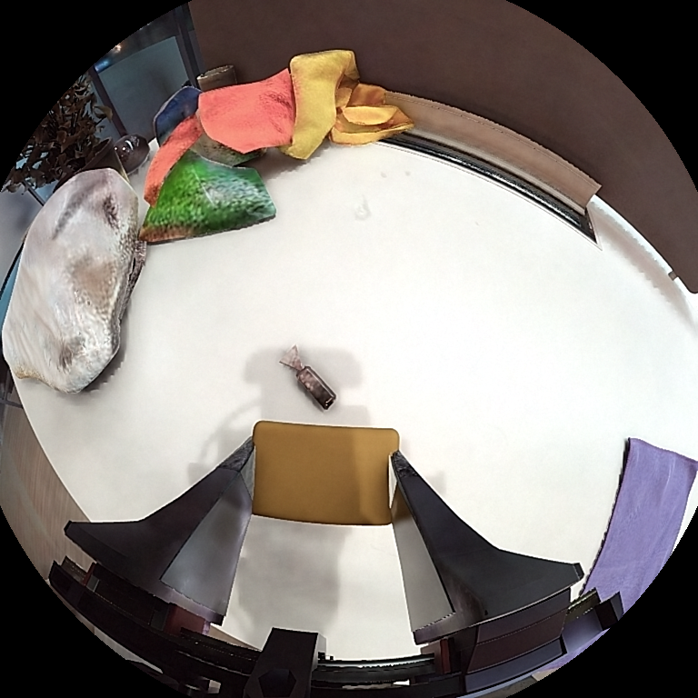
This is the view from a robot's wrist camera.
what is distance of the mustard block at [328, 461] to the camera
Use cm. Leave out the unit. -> 9.4
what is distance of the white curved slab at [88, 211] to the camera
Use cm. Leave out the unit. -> 12.8
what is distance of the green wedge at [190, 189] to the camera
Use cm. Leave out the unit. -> 21.2
